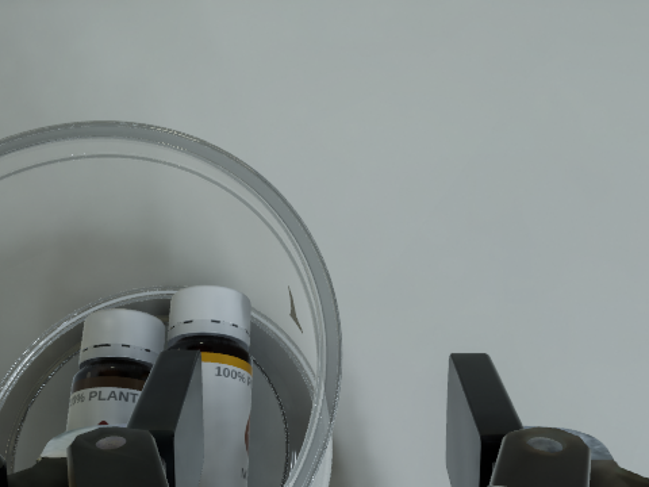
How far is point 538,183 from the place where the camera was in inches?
11.80

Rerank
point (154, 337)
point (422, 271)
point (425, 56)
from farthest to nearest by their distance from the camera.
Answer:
point (425, 56) → point (422, 271) → point (154, 337)

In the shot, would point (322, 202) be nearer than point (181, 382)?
No

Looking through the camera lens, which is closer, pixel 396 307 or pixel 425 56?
pixel 396 307

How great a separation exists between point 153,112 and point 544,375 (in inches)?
5.75

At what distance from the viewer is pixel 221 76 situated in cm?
33.0

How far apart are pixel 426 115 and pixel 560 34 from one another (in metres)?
0.05

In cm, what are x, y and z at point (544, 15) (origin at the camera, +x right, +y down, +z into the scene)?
(6.9, -7.2, 32.6)

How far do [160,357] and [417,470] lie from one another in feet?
0.38

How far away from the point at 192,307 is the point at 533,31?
0.465 feet

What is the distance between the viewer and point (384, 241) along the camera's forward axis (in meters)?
0.30

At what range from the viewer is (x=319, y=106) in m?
0.32

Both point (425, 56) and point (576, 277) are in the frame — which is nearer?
point (576, 277)

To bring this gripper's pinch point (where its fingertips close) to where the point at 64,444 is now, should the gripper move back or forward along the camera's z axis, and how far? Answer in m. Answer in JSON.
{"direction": "back", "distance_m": 0.036}

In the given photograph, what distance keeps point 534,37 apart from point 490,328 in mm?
99

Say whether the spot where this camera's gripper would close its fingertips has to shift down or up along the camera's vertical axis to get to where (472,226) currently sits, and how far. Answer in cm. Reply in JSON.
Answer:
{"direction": "up", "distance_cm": 3.3}

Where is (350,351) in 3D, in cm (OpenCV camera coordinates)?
(0.7, 3.0, 28.4)

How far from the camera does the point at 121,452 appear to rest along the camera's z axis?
0.433 ft

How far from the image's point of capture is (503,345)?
27.9 cm

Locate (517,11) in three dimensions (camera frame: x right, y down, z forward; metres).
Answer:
(0.061, -0.074, 0.328)

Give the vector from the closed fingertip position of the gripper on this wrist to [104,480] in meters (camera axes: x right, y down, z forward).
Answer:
(-0.026, 0.000, -0.059)

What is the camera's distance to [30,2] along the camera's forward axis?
35.4 cm

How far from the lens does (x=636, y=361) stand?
27.3 cm

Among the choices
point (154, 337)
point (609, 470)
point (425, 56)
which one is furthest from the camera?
point (425, 56)

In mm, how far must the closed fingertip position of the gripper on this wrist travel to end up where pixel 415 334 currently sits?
104

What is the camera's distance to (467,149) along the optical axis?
1.009ft

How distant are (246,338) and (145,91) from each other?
4.05 inches
